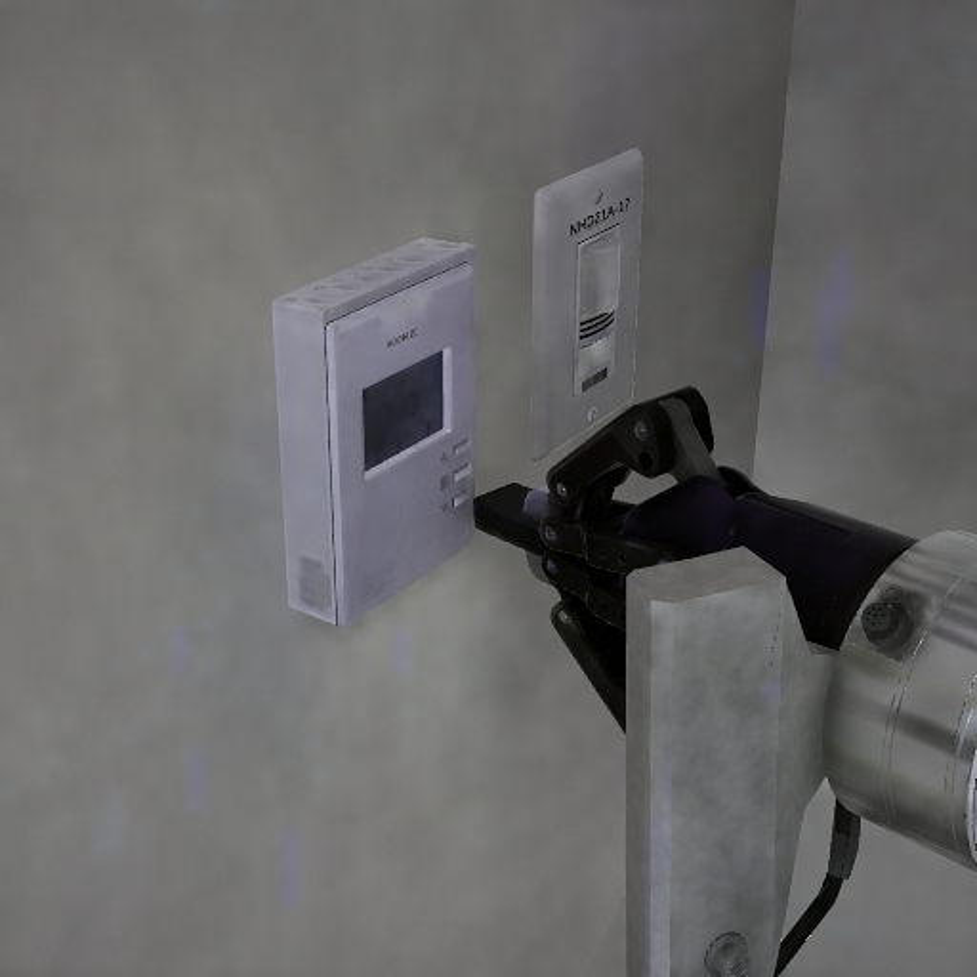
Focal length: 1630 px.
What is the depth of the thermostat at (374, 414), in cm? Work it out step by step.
Real size: about 12.2 cm
Opposite edges: (374, 258), (374, 608)
Apparent size = 608 - 258 = 350 px
Depth = focal length * real size / apparent size = 1630 * 12.2 / 350 = 56.8 cm
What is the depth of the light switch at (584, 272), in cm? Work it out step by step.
Real size: about 11.5 cm
Opposite edges: (578, 434), (589, 166)
Apparent size = sqrt((589 - 578)^2 + (434 - 166)^2) = 268 px
Depth = focal length * real size / apparent size = 1630 * 11.5 / 268 = 69.9 cm
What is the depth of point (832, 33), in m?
0.770
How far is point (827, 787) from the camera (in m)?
0.934
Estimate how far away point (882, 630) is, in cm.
42.5
